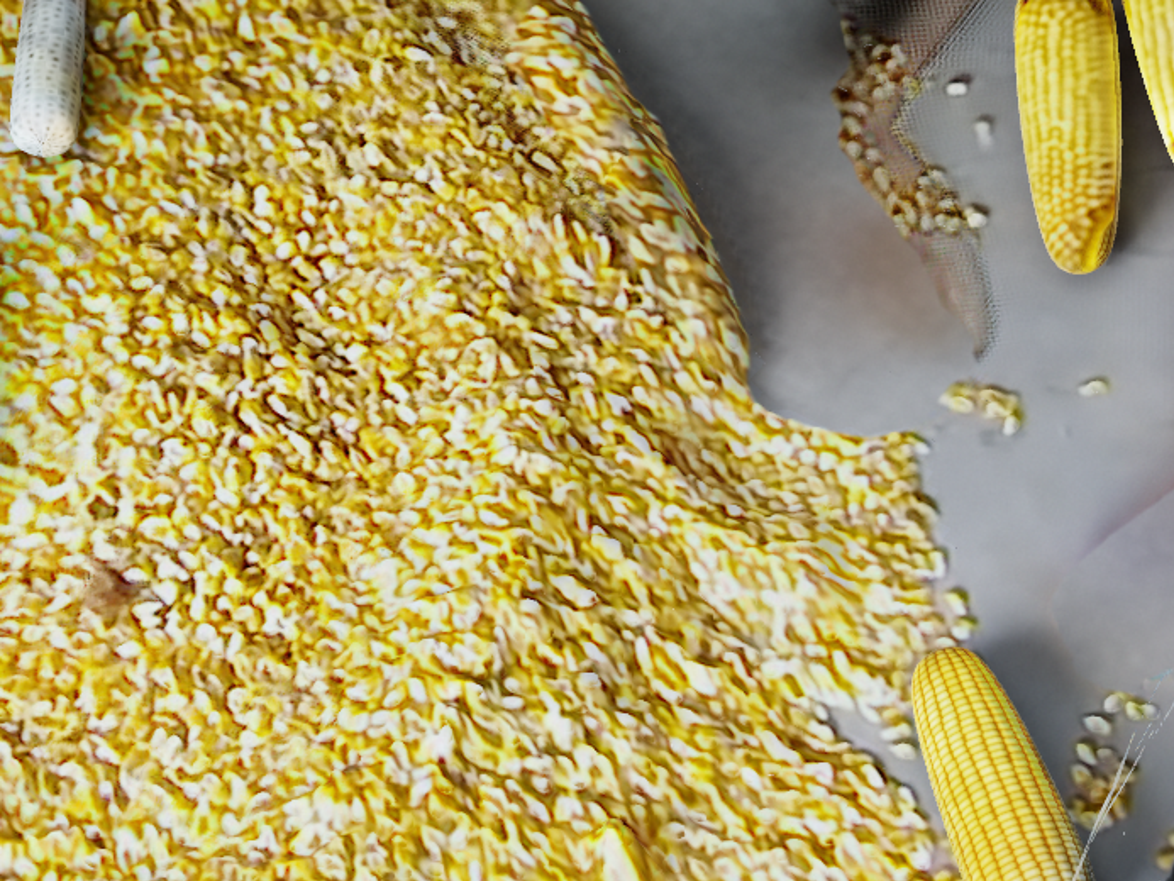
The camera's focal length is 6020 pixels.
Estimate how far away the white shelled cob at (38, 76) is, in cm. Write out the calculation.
Real size ≈ 3.3 cm
Edge pixels: (13, 74), (82, 80)
Apparent size = √((82 - 13)² + (80 - 74)²) = 69 px
Depth = focal length × real size / apparent size = 6020 × 3.3 / 69 = 287.9 cm
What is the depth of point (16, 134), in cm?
291.9
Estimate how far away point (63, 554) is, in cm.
284.7
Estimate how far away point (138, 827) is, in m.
2.788
